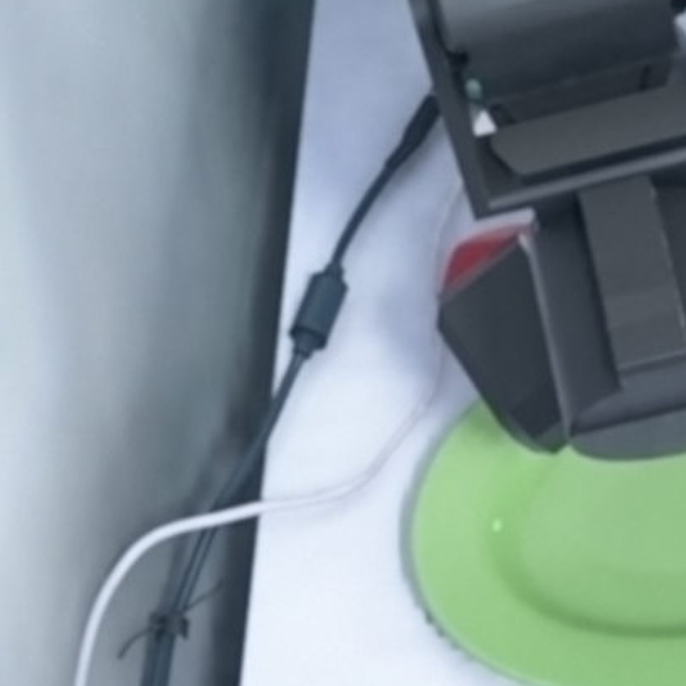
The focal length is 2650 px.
<question>distance from camera to the black cable @ (328, 290) (inches)? Answer in a sentence.</question>
<answer>The depth of the black cable @ (328, 290) is 39.1 inches.</answer>
<question>Compare the depth of pixel (160, 372) and pixel (577, 288); which is closer to the camera? Answer in a sentence.</question>
<answer>Of pixel (160, 372) and pixel (577, 288), the one in front from the camera's view is pixel (577, 288).</answer>
<question>I'd like to know the distance between the black cable @ (328, 290) and pixel (89, 389). I need it in inches. Answer in a sentence.</question>
<answer>The distance of the black cable @ (328, 290) from pixel (89, 389) is about 4.1 inches.</answer>
<question>What's the depth of pixel (676, 379) in this frame (inches)? Answer in a sentence.</question>
<answer>From where the picture was taken, pixel (676, 379) is about 26.5 inches away.</answer>
<question>Distance of pixel (217, 340) from camera < 90 inches?</question>
<answer>yes</answer>
